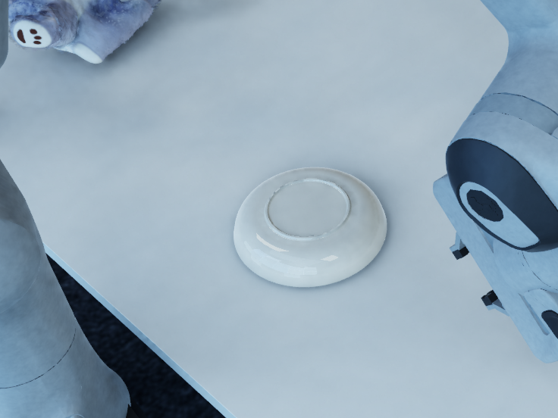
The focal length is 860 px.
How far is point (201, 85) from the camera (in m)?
1.213
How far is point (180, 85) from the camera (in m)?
1.217
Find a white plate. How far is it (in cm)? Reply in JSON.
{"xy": [289, 214], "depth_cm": 98.8}
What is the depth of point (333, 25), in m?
1.300
